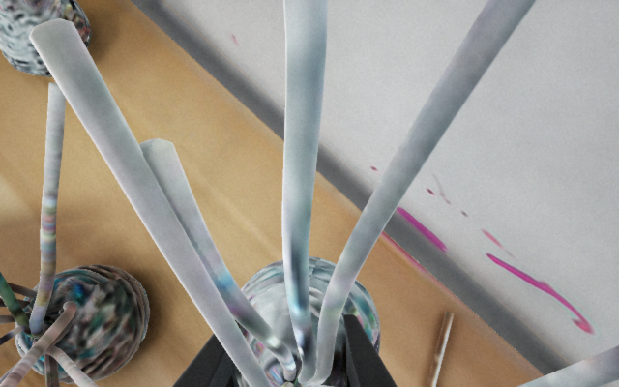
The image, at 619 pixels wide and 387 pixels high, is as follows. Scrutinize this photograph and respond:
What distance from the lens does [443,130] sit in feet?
0.127

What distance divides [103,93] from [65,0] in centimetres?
31.6

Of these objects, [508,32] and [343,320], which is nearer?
[508,32]

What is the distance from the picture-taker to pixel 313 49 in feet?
0.106

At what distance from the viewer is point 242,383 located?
95mm

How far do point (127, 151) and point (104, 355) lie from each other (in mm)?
234

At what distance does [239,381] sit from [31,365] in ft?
0.394

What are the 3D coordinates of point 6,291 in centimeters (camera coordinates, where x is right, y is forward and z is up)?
(-14.1, 17.7, -4.6)

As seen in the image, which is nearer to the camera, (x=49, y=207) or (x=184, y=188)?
(x=184, y=188)

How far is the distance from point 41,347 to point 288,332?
0.463ft

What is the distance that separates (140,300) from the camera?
236 millimetres

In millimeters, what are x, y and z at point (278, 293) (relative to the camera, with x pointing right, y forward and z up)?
(-8, 102, -27)

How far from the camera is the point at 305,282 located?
0.047 m

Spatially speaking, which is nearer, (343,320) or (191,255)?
(191,255)

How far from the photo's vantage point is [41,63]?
0.887 feet

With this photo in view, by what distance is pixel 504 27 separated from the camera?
34 millimetres

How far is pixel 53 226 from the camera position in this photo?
0.558 ft
